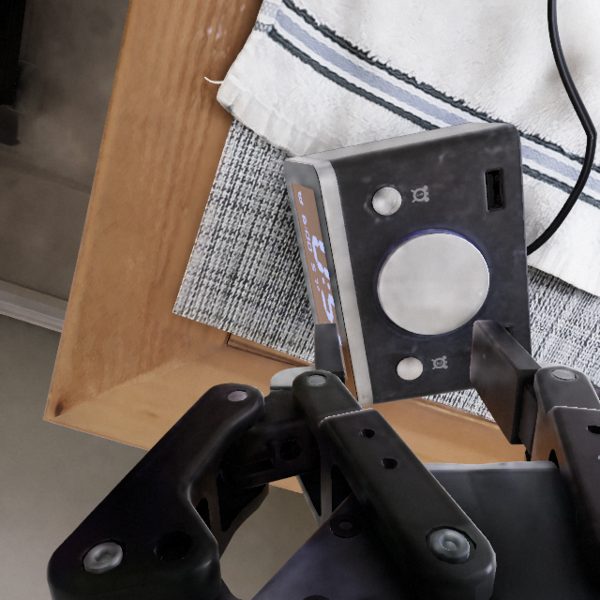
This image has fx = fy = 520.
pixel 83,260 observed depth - 26.0 cm.
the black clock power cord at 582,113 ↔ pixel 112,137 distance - 20.0 cm.
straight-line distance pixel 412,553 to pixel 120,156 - 22.3 cm.
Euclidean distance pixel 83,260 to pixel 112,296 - 2.2 cm.
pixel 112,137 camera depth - 24.1 cm.
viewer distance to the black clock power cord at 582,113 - 20.2 cm.
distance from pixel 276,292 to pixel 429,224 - 10.0 cm.
